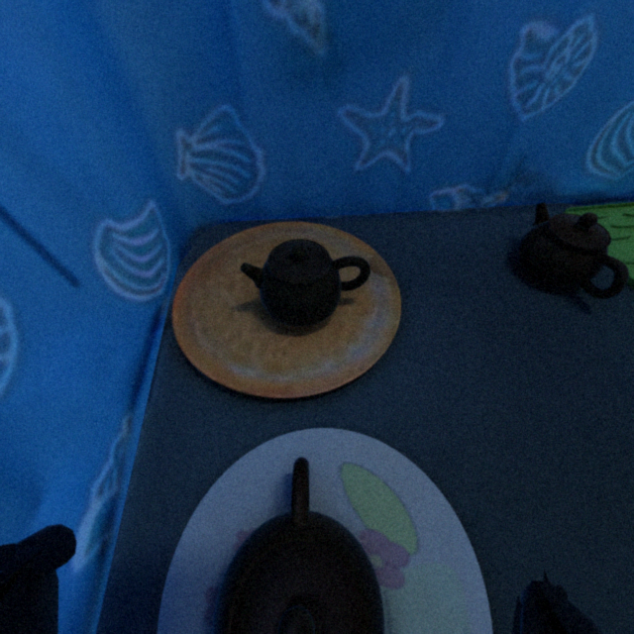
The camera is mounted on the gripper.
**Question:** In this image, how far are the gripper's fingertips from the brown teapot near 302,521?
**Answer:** 2.4 in

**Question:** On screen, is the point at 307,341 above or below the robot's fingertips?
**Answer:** above

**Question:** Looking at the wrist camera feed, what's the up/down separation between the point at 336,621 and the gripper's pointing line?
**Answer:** down by 1.8 in

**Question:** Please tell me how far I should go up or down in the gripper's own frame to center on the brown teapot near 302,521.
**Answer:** down by 1.0 in

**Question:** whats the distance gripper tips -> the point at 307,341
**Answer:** 7.3 in

